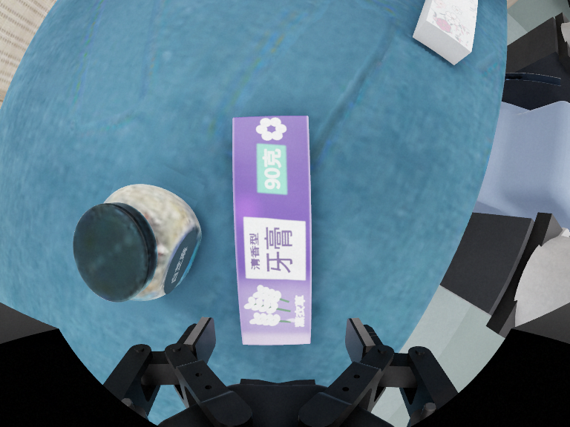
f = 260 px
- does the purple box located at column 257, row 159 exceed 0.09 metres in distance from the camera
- Yes.
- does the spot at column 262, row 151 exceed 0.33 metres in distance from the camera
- No.
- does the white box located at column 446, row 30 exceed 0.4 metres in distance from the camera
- No.
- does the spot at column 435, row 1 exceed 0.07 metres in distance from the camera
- Yes.
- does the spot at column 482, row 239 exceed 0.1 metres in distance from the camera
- Yes.
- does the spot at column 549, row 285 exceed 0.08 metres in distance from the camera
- Yes.
